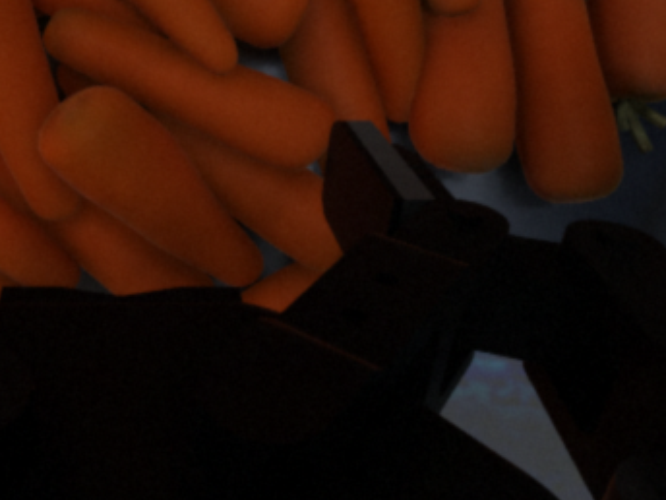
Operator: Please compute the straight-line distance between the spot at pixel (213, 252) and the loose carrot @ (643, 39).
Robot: 0.222 meters
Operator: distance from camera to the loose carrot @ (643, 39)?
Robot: 0.375 meters
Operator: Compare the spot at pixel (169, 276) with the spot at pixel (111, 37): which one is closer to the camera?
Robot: the spot at pixel (111, 37)
